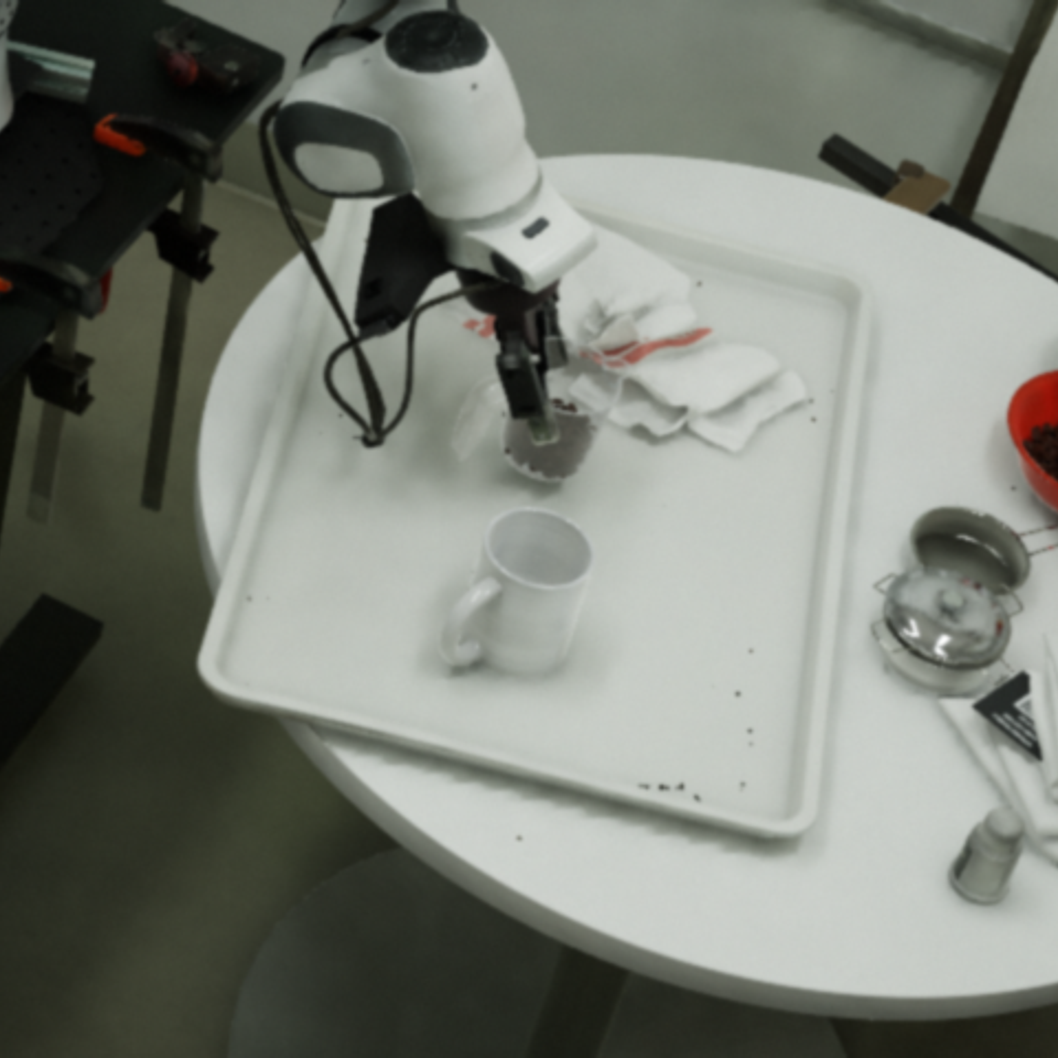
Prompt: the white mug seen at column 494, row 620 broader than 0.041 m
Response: yes

